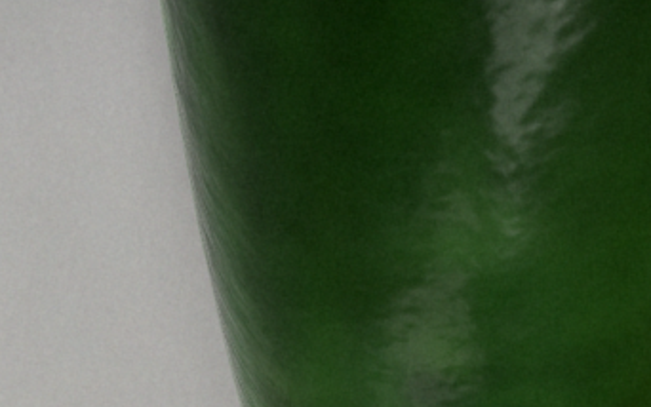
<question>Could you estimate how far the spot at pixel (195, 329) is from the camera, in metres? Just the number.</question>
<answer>0.175</answer>
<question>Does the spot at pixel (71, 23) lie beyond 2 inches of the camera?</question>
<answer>yes</answer>
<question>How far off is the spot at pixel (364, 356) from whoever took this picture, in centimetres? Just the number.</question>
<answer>12.4</answer>
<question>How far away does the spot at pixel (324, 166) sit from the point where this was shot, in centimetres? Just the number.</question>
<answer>11.5</answer>
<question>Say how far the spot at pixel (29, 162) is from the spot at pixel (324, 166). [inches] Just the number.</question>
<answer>2.2</answer>
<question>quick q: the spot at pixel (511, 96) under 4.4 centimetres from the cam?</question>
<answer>no</answer>
